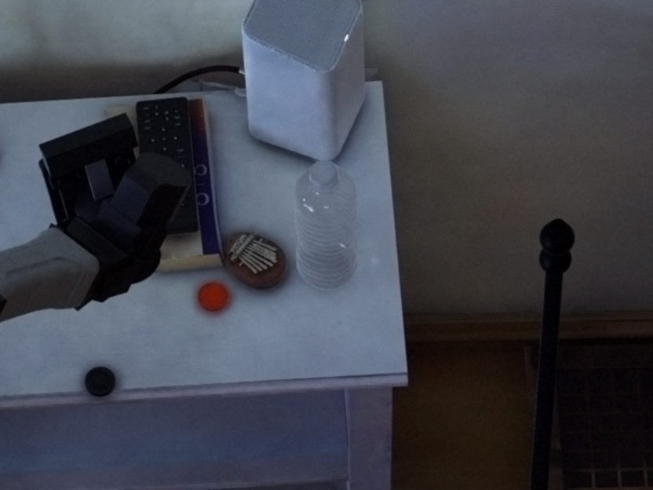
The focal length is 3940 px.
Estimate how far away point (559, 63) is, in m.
4.283
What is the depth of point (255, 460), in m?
4.350
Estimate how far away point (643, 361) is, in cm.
474.3
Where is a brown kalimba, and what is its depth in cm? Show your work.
Position in the image: (265, 261)
Endpoints: (224, 244), (284, 277)
Size in pixels = √((284 - 224)² + (277 - 244)²) = 68 px
True size ≈ 7.2 cm
Depth = focal length × true size / size in pixels = 3940 × 7.2 / 68 = 417.2 cm
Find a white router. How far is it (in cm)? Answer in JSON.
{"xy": [300, 11], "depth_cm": 405.0}
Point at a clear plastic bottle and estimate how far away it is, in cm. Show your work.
Position in the image: (322, 232)
Endpoints: (295, 227), (356, 227)
Size in pixels = 356 - 295 = 61 px
True size ≈ 6.2 cm
Depth = focal length × true size / size in pixels = 3940 × 6.2 / 61 = 400.5 cm
